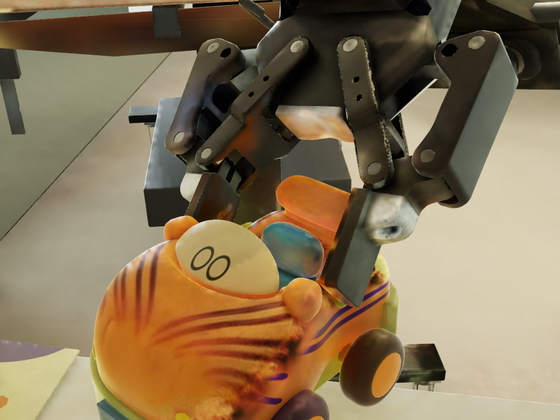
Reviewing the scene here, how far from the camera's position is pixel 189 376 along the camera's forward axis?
237 millimetres

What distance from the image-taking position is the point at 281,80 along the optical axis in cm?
30.9

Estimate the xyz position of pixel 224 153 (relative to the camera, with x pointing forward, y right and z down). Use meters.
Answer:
(0.313, -0.023, -0.023)

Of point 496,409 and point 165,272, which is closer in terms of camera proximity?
point 165,272

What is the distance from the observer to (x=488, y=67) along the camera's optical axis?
265mm

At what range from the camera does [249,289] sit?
252mm

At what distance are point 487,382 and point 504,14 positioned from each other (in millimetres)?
1120

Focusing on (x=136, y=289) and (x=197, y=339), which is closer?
(x=197, y=339)

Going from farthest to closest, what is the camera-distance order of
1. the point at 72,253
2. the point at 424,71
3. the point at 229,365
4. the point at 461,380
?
the point at 72,253 → the point at 461,380 → the point at 424,71 → the point at 229,365

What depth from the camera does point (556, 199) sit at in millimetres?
1968

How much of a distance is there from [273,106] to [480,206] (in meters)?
1.702

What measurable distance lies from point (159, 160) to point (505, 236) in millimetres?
833

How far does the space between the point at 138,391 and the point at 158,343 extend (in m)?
0.017

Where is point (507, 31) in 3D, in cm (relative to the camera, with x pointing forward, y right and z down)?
(36.4, 10.8, -8.5)

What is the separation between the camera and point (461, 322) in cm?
152.3

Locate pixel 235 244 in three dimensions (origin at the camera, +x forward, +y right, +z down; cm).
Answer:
(26.3, -1.5, 1.2)

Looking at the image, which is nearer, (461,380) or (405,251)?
(461,380)

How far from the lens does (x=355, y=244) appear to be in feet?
0.871

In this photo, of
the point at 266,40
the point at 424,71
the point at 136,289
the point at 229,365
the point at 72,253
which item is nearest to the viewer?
the point at 229,365

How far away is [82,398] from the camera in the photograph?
345mm

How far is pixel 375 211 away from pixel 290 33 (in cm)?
10.1

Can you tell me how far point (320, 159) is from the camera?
1.548 m

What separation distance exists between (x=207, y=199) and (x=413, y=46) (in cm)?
10.0
